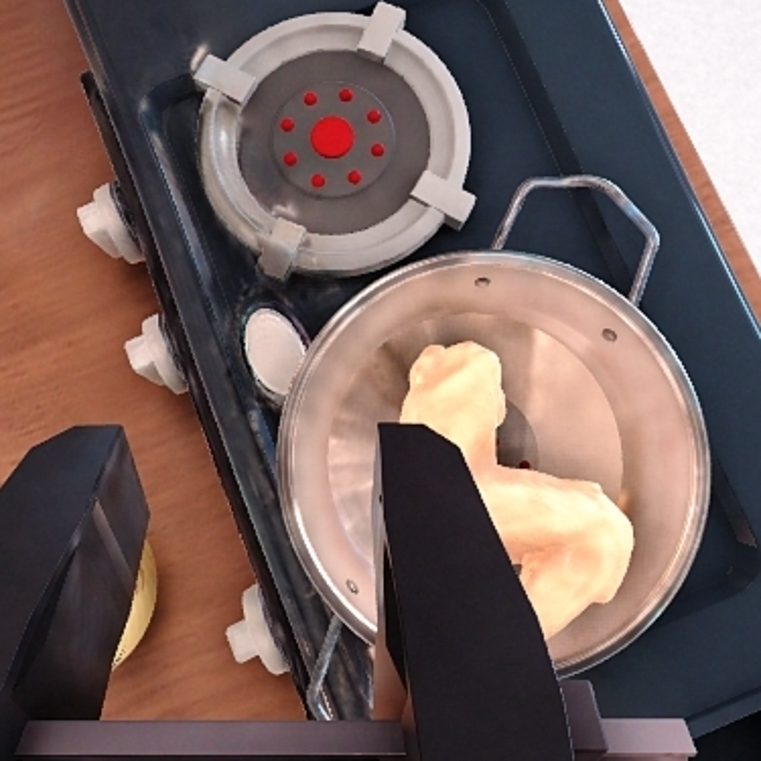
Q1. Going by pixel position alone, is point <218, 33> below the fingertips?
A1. No.

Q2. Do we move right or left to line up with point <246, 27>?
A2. Looks like left.

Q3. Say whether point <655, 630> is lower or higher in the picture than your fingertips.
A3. In the picture, point <655, 630> appears lower than the fingertips.

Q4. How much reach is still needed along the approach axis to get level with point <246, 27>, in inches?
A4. It's 6.0 inches.

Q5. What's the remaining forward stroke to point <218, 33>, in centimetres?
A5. About 15.1 centimetres, forward only.

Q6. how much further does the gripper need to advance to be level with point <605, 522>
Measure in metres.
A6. Around 0.017 metres to go.

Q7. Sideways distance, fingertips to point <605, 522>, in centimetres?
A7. About 7.3 centimetres right, I think.

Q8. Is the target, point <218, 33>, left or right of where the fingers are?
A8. Left, that's it.

